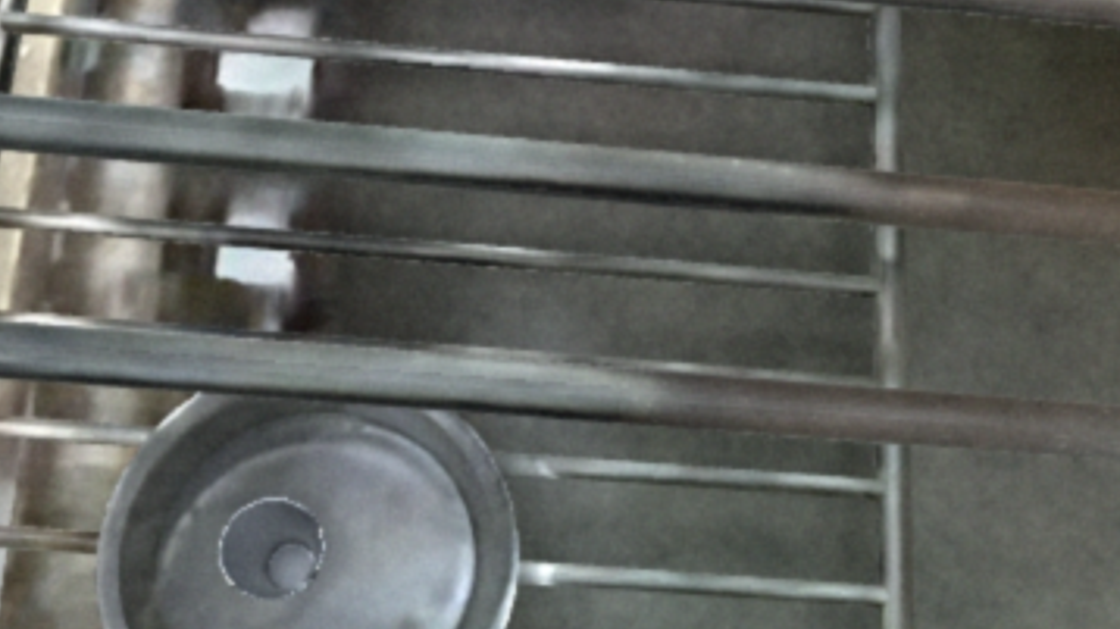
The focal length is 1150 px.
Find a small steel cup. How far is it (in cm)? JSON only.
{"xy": [258, 549], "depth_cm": 74.4}
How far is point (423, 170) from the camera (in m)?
0.352
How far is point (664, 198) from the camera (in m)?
0.358
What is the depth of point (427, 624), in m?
0.765
